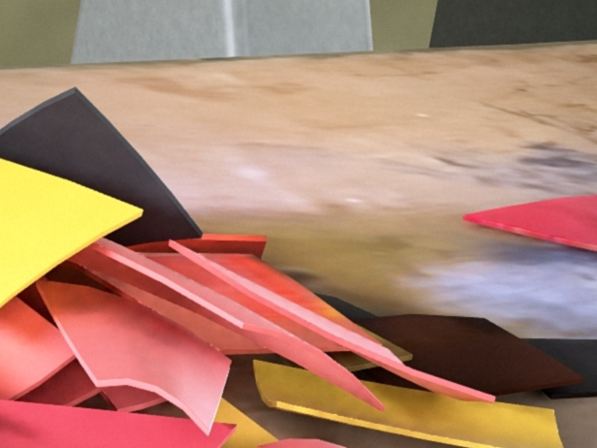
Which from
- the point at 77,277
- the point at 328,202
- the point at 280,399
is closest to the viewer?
the point at 280,399

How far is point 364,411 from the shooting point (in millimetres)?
937

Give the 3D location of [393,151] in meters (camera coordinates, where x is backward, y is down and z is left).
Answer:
(-1.176, -0.021, -0.028)

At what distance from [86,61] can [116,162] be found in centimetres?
98.5

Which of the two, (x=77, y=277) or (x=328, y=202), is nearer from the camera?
(x=77, y=277)

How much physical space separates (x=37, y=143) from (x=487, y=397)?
4.67 inches

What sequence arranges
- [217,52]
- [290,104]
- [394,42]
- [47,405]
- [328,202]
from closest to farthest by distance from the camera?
[47,405] → [328,202] → [290,104] → [217,52] → [394,42]

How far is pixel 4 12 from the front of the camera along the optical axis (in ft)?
8.480

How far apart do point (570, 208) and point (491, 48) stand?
18.6cm

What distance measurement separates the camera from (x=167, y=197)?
0.903 m

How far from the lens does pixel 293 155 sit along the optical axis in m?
1.153

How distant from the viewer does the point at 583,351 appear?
1.021 m

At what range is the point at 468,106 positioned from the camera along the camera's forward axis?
4.070 feet

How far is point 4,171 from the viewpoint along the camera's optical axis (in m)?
0.873

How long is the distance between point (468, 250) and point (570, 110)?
174 mm

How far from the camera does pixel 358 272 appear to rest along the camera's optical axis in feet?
3.468

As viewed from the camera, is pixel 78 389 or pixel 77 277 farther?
pixel 77 277

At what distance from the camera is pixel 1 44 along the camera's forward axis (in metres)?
2.592

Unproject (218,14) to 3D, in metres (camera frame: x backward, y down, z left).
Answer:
(-1.806, -0.094, 0.036)

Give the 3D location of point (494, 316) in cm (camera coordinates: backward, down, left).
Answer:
(-104.1, 2.4, -5.1)

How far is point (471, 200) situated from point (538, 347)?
5.13 inches

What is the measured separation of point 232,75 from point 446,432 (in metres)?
0.312

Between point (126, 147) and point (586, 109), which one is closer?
point (126, 147)
